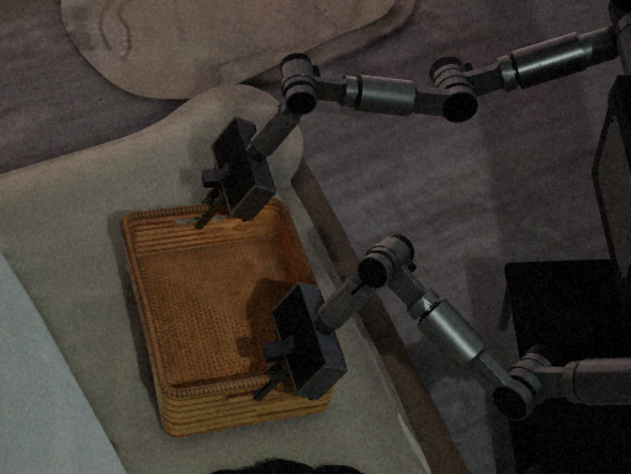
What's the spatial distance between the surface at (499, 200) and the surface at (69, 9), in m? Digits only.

1.1

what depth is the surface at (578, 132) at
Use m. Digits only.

3.6

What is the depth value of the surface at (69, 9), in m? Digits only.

3.8

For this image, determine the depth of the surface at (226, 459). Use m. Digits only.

2.5

